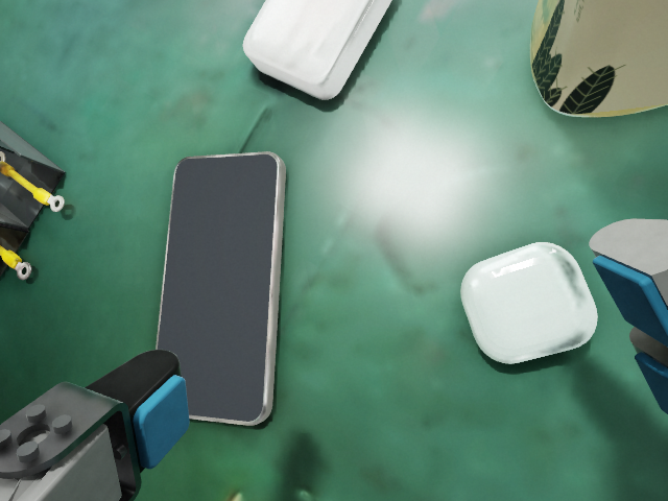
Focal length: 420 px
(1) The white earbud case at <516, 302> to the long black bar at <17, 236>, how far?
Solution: Approx. 337 millimeters
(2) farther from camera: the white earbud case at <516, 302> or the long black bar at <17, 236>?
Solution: The long black bar
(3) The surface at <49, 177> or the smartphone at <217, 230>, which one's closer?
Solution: The smartphone at <217, 230>
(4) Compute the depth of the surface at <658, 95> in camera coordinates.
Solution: Approx. 191 millimeters
